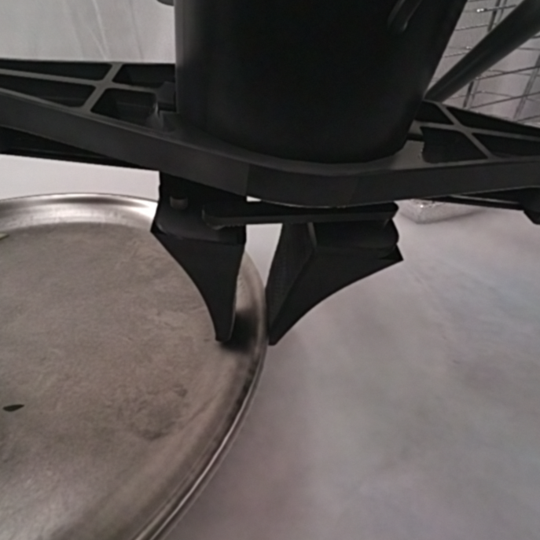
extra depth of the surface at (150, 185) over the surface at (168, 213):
32.1 cm
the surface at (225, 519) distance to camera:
11.4 cm
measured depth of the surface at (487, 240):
31.4 cm
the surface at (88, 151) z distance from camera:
9.2 cm
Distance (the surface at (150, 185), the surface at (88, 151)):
34.0 cm
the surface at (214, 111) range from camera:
7.1 cm
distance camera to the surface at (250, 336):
13.3 cm
